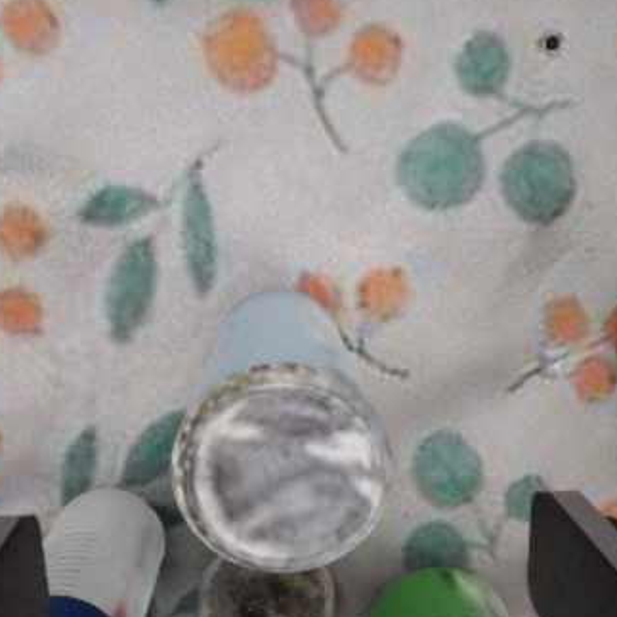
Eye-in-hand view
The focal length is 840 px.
- Report the depth value at the blue-capped white bottle @ (88, 581). [centimeters] Roughly is fine.
= 27
- What is the true 3D distance from the surface at (528, 249) to the blue-capped white bottle @ (88, 581) in centimeters? Roughly is fine.
= 21
- What is the direct line distance between the surface at (528, 23) and the surface at (476, 178) in centimeters? Roughly is fine.
= 6
- Measure the surface at (409, 375) to the surface at (486, 354), straight line. [centimeters] Roughly is fine.
= 3
- Between the surface at (392, 216) and the surface at (520, 595), what's the distance in centimeters? Roughly is fine.
= 18
- Let me know the depth of the surface at (486, 354). [centimeters] Roughly is fine.
= 35
- Find the depth of the surface at (528, 23). [centimeters] Roughly is fine.
= 33
